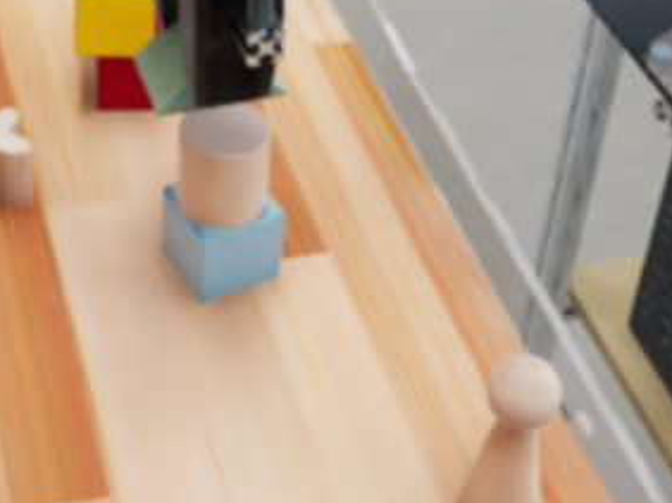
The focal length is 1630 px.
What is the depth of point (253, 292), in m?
0.541
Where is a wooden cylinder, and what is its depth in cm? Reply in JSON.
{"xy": [213, 187], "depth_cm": 51.2}
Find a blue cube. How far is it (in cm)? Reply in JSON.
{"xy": [187, 241], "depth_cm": 53.0}
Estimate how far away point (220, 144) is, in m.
0.509
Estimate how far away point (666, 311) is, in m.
0.999
